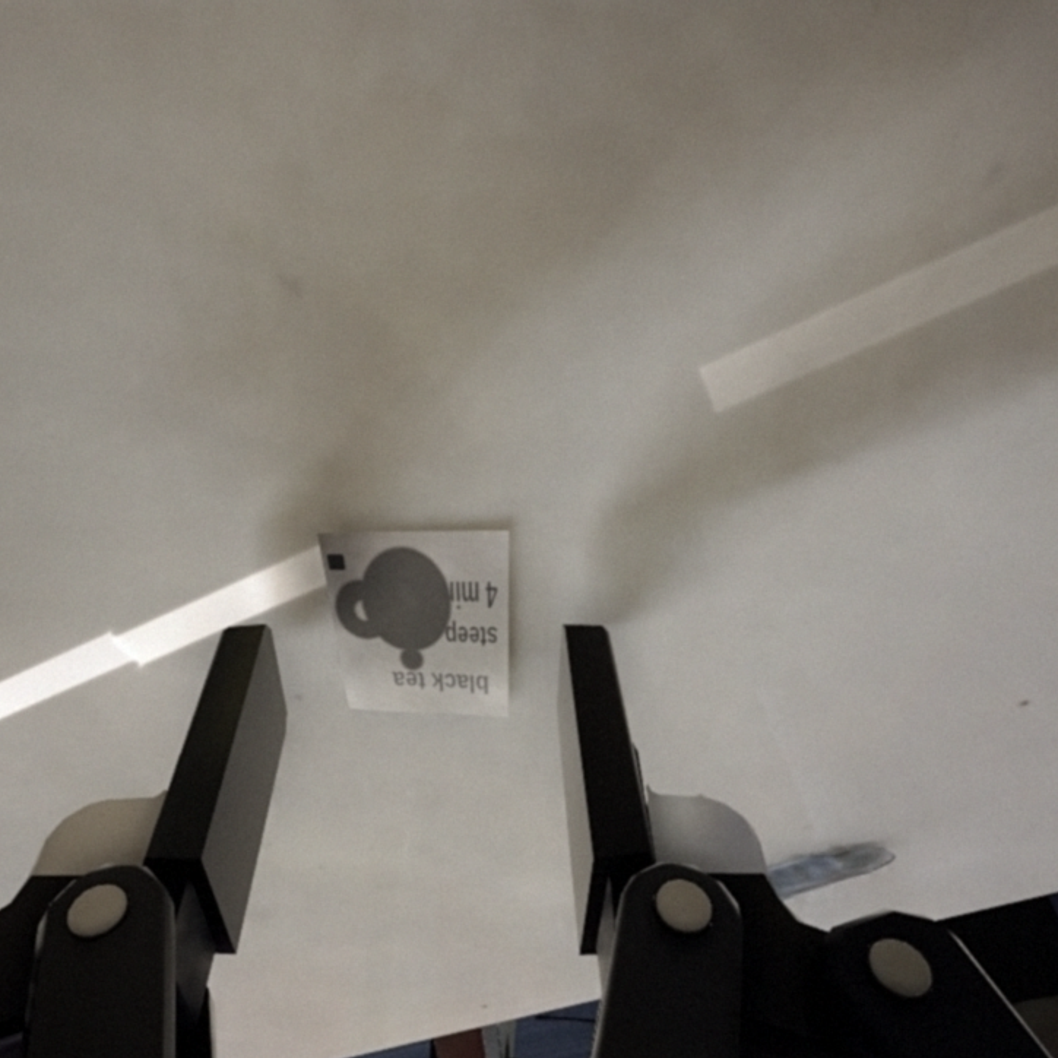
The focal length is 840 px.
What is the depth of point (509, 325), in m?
0.100
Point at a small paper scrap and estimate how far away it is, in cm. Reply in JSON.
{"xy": [402, 610], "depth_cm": 12.7}
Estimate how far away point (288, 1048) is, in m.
0.232
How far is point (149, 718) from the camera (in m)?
0.145
